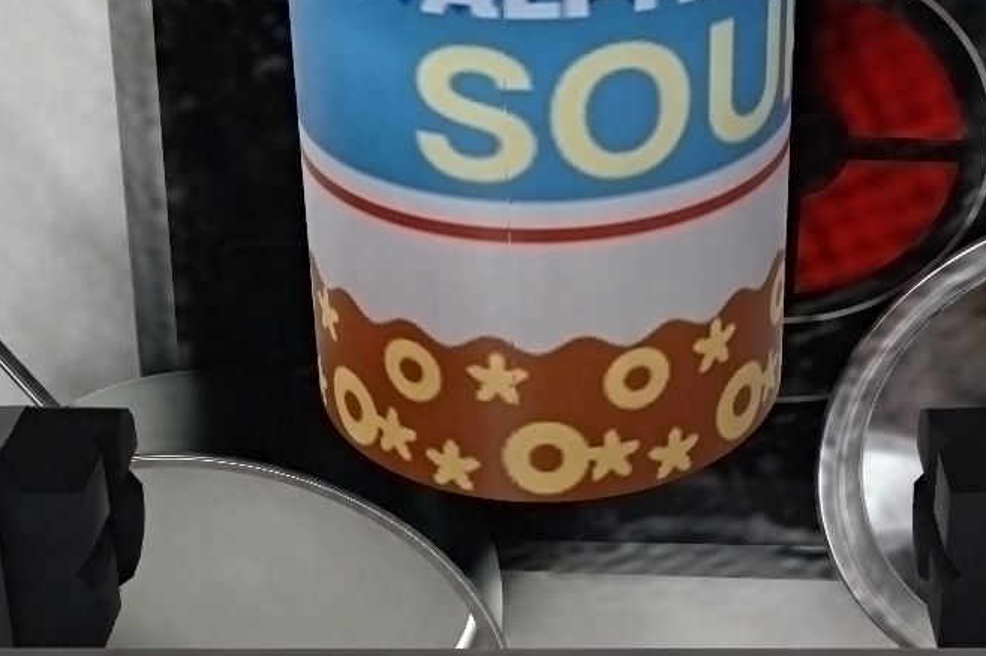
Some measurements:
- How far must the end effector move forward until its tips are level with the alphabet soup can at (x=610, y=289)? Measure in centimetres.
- 3.4 cm.
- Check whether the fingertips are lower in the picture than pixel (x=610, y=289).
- Yes.
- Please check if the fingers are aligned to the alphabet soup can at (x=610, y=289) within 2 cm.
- Yes.
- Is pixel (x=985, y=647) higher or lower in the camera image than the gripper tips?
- Lower.
